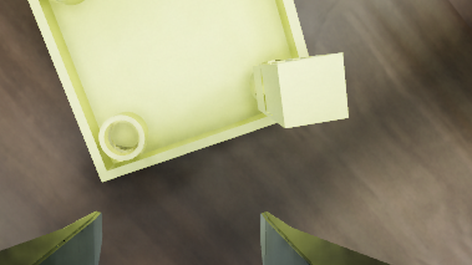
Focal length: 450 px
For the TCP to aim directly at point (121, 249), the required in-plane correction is 2 inches to the left and 2 inches down.
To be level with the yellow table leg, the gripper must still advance 2 inches.
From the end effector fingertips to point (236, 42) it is 8 inches.
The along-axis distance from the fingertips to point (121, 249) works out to 7 inches.
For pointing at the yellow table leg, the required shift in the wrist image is up.
